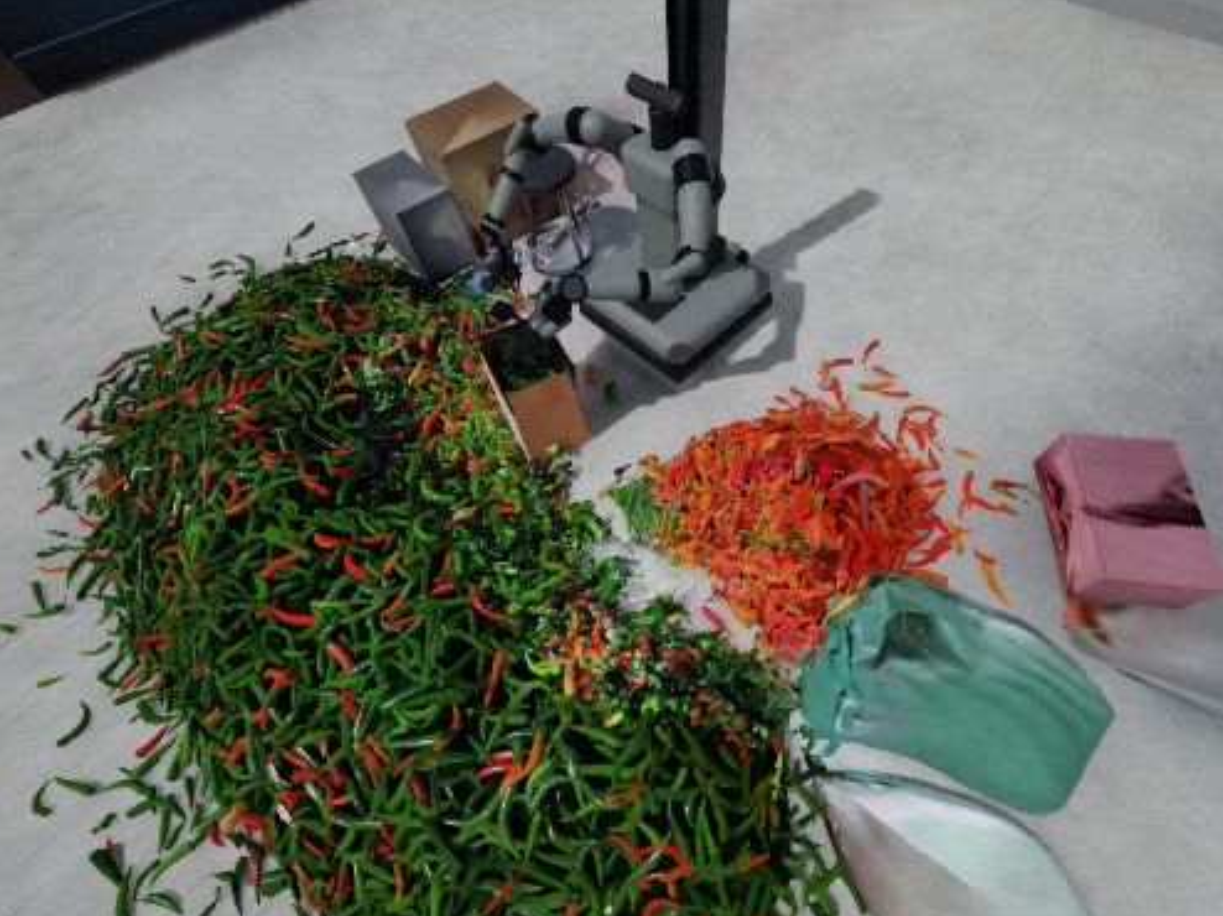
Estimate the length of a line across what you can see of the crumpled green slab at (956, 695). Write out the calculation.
Real span ≈ 37.6 cm
Endpoints: (923, 763), (997, 615)
Apparent span = √((997 − 923)² + (763 − 615)²) = 165 px
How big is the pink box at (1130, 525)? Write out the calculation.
Real span ≈ 45.0 cm
Endpoints: (1110, 436), (1149, 606)
Apparent span = √((1149 − 1110)² + (606 − 436)²) = 174 px
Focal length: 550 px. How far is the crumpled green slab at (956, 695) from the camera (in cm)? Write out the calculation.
Depth = focal length × real span ÷ apparent span = 550 × 37.6 ÷ 165 = 125.3 cm
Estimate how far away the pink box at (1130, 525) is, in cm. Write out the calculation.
Depth = focal length × real span ÷ apparent span = 550 × 45.0 ÷ 174 = 142.2 cm
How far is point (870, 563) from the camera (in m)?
1.436
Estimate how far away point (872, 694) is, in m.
1.205
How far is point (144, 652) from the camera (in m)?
1.434
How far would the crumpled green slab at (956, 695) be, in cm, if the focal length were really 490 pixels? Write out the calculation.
Depth = focal length × real span ÷ apparent span = 490 × 37.6 ÷ 165 = 111.7 cm
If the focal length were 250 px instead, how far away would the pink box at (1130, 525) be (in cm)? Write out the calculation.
Depth = focal length × real span ÷ apparent span = 250 × 45.0 ÷ 174 = 64.7 cm
